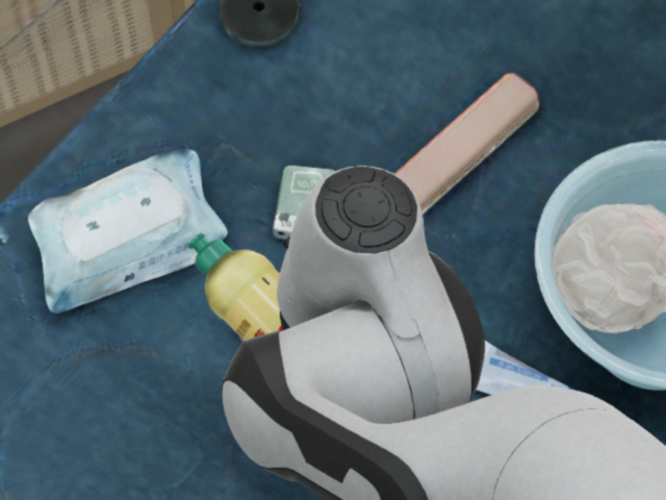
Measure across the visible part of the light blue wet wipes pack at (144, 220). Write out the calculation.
Actual span ≈ 17.1 cm
Edge pixels: (42, 261), (204, 197)
Span in the image = √((204 − 42)² + (261 − 197)²) = 174 px
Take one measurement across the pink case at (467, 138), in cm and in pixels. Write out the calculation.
Actual span ≈ 4.7 cm
Edge pixels: (452, 121), (483, 156)
Span in the image = √((483 − 452)² + (156 − 121)²) = 47 px
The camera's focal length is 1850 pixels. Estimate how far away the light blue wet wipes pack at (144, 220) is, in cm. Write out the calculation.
Distance = focal length × actual span ÷ span in the image = 1850 × 17.1 ÷ 174 = 181.8 cm
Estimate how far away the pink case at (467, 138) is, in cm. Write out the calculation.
Distance = focal length × actual span ÷ span in the image = 1850 × 4.7 ÷ 47 = 185.0 cm
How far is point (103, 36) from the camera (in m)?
2.636
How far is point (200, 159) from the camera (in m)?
1.875
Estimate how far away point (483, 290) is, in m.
1.819
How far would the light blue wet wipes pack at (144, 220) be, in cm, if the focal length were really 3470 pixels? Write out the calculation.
Distance = focal length × actual span ÷ span in the image = 3470 × 17.1 ÷ 174 = 341.0 cm
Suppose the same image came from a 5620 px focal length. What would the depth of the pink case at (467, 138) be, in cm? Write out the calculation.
Distance = focal length × actual span ÷ span in the image = 5620 × 4.7 ÷ 47 = 562.0 cm
